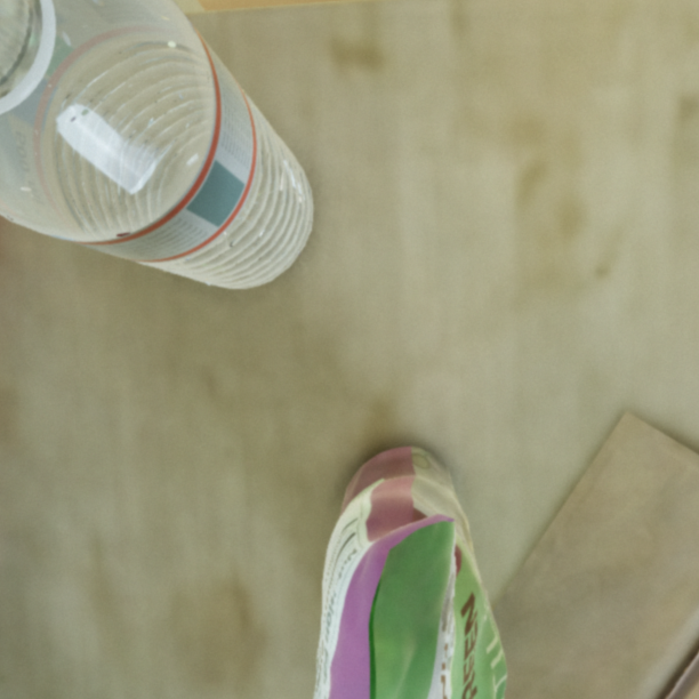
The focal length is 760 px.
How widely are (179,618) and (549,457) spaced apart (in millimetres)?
176

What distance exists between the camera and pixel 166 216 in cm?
18.7

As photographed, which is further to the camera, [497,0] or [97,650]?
[97,650]

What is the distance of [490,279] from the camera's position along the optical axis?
1.017 feet

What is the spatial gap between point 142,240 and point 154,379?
14.3cm

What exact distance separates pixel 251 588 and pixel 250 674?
3.9cm

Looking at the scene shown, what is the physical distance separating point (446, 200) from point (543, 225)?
4.0 cm

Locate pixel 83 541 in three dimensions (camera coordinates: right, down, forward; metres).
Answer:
(-0.117, 0.086, 0.333)

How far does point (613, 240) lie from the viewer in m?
0.303

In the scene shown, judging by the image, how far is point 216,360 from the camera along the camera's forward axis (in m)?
0.325

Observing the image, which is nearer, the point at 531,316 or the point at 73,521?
the point at 531,316

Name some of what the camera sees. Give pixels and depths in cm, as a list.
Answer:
- clear water bottle (112,109): 16.1 cm

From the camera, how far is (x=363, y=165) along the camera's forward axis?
12.49 inches

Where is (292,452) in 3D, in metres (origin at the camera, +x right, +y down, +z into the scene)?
(-0.024, 0.045, 0.321)

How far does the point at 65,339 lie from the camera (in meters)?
0.334

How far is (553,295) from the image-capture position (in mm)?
307

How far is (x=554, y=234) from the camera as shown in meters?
0.307

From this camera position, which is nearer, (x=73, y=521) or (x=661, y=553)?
(x=661, y=553)
